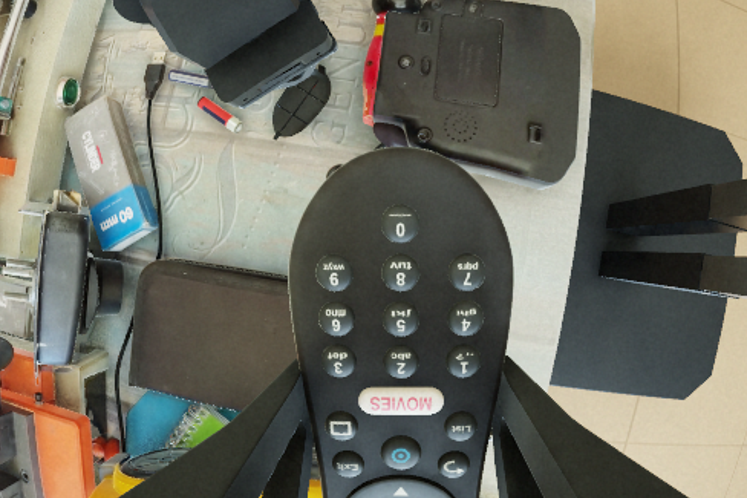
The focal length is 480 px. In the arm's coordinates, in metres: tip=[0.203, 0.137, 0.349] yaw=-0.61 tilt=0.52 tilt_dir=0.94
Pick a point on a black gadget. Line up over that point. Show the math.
Black gadget: at (461, 51)
Going straight down, the gripper lands at: (402, 288)
Gap right in the image ≈ 0.046 m
Gap up in the image ≈ 0.165 m
Image right, in the arm's axes = (cos(yaw), sin(yaw)) = (cos(-0.61), sin(-0.61)) = (0.820, -0.573)
Image up, in the arm's axes = (-sin(yaw), cos(yaw)) = (0.573, 0.820)
Move = gap right × image right + gap up × image up = 0.046 × (0.820, -0.573) + 0.165 × (0.573, 0.820) = (0.132, 0.109) m
Goal = tip + move = (0.203, 0.137) + (0.132, 0.109) = (0.335, 0.246) m
Distance to move = √(0.132² + 0.109²) = 0.171 m
Already lined up (within 0.02 m)? 0.171 ≥ 0.02, so no
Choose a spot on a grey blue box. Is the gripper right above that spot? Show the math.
Grey blue box: at (104, 173)
Going straight down, the gripper lands at: (402, 288)
Gap right in the image ≈ -0.233 m
Gap up in the image ≈ 0.097 m
Image right, in the arm's axes = (cos(yaw), sin(yaw)) = (cos(-0.61), sin(-0.61)) = (0.820, -0.573)
Image up, in the arm's axes = (-sin(yaw), cos(yaw)) = (0.573, 0.820)
Move = gap right × image right + gap up × image up = -0.233 × (0.820, -0.573) + 0.097 × (0.573, 0.820) = (-0.135, 0.213) m
Goal = tip + move = (0.203, 0.137) + (-0.135, 0.213) = (0.068, 0.350) m
Distance to move = √((-0.135)² + 0.213²) = 0.252 m
Lined up (within 0.02 m)? 0.252 ≥ 0.02, so no
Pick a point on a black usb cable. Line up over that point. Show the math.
Black usb cable: at (158, 65)
Going straight down, the gripper lands at: (402, 288)
Gap right in the image ≈ -0.199 m
Gap up in the image ≈ 0.190 m
Image right, in the arm's axes = (cos(yaw), sin(yaw)) = (cos(-0.61), sin(-0.61)) = (0.820, -0.573)
Image up, in the arm's axes = (-sin(yaw), cos(yaw)) = (0.573, 0.820)
Move = gap right × image right + gap up × image up = -0.199 × (0.820, -0.573) + 0.190 × (0.573, 0.820) = (-0.054, 0.270) m
Goal = tip + move = (0.203, 0.137) + (-0.054, 0.270) = (0.149, 0.407) m
Distance to move = √((-0.054)² + 0.270²) = 0.275 m
Already lined up (within 0.02 m)? 0.275 ≥ 0.02, so no
